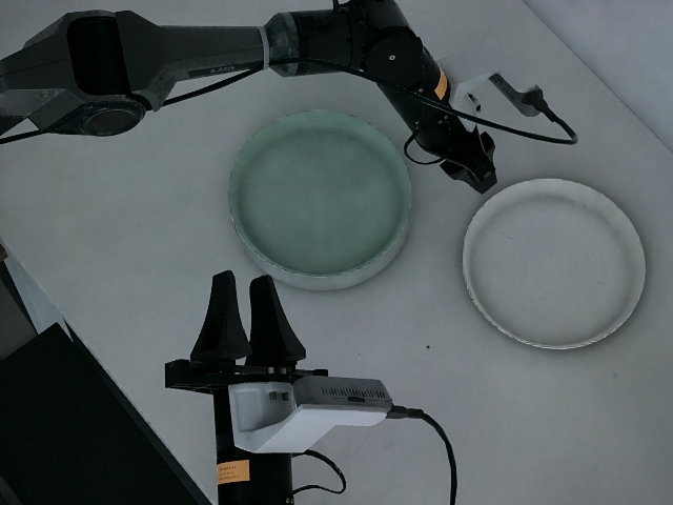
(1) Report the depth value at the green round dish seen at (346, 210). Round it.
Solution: around 5 ft
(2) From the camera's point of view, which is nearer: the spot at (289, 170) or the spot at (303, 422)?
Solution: the spot at (303, 422)
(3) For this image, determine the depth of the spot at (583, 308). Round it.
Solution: around 5 ft
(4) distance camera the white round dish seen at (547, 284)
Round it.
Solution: around 5 ft
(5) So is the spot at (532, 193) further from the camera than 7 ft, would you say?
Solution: no
